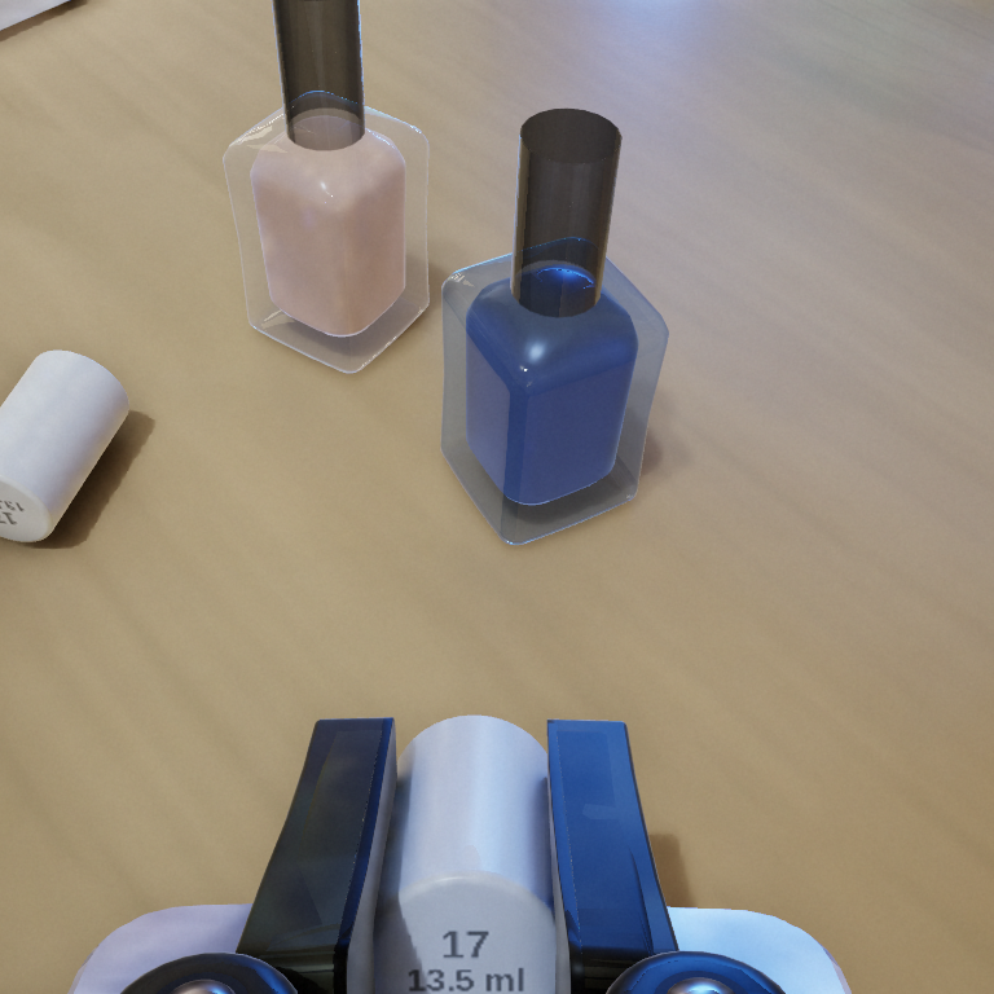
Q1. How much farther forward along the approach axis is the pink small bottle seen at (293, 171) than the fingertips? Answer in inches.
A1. Still 3.6 in.

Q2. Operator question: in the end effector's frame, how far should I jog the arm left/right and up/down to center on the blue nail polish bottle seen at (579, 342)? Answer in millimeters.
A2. It's 14 mm right and 38 mm up.

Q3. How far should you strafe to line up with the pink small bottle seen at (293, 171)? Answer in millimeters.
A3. It comes to 30 mm left.

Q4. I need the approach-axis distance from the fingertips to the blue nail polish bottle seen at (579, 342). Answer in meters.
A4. Around 0.060 m to go.

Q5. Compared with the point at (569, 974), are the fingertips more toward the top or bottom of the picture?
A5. The fingertips are closer to the top edge than the point at (569, 974).

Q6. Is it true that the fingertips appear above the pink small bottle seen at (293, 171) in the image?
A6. No.

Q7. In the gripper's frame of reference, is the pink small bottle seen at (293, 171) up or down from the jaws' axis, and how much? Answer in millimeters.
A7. It's 61 mm up.

